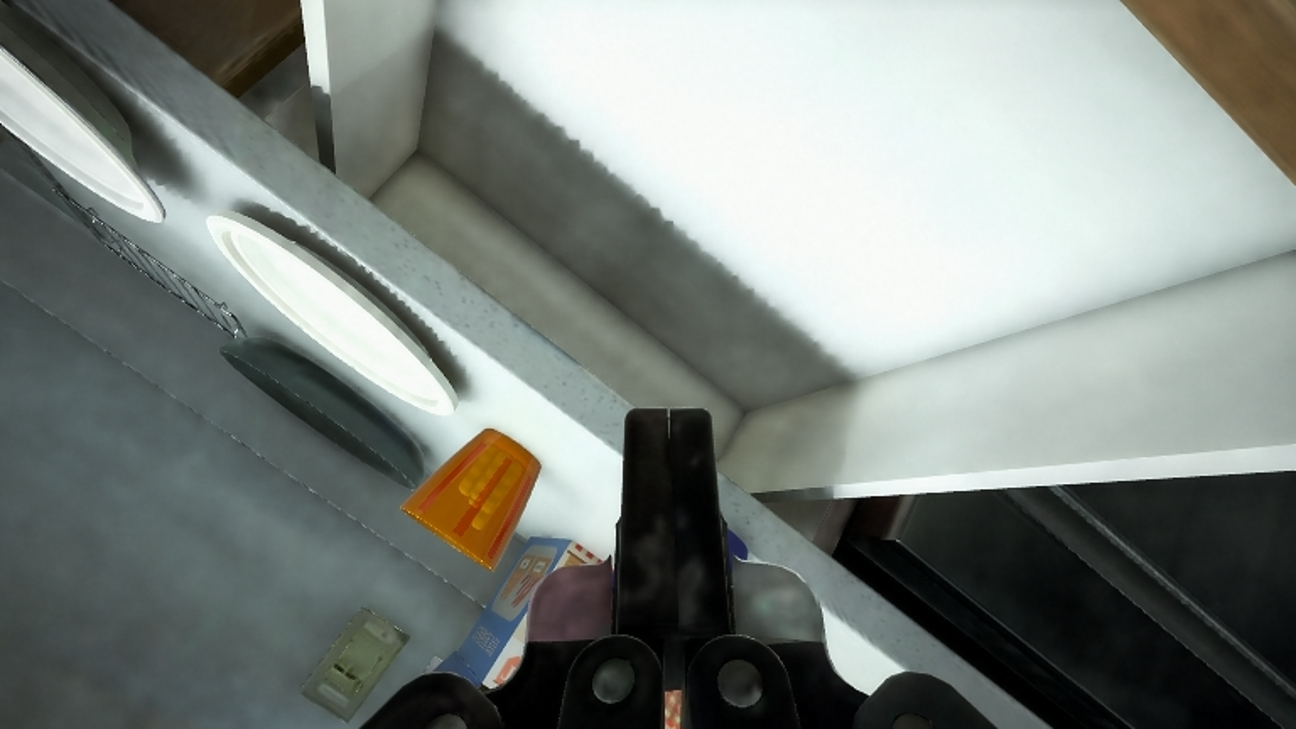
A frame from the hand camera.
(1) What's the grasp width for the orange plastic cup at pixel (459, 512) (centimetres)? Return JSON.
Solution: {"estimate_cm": 6.5}
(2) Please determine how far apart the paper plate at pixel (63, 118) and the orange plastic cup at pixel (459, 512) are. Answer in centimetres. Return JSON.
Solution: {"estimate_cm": 32.5}
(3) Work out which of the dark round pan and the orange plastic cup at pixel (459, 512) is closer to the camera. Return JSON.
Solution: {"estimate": "orange plastic cup"}
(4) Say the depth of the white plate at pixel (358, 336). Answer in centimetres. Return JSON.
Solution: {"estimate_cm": 50.3}
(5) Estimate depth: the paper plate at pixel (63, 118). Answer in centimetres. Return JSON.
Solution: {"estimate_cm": 41.0}
